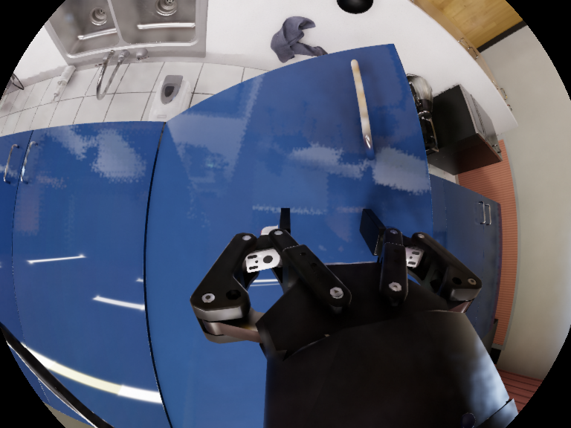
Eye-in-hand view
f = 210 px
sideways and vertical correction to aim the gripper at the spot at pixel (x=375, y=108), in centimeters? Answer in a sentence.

Aiming the tool tip at the spot at pixel (x=375, y=108) without moving forward requires 5.5cm right and 9.4cm up.

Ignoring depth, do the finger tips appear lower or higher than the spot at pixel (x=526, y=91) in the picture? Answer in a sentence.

In the picture, the finger tips appear lower than the spot at pixel (x=526, y=91).

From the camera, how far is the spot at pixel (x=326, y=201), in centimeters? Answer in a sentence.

The estimated depth of the spot at pixel (x=326, y=201) from the camera is 19.1cm.

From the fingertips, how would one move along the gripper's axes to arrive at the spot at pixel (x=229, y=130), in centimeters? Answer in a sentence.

In the tool frame, the spot at pixel (x=229, y=130) is offset from the fingertips by 11.0cm left, 6.6cm up and 13.2cm forward.

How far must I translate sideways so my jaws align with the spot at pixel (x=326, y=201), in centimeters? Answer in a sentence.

Measured sideways from the fingers, the position of the spot at pixel (x=326, y=201) is 0.4cm right.

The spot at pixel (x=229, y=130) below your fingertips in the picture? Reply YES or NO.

NO.

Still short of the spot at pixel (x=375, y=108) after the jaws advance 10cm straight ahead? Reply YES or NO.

NO

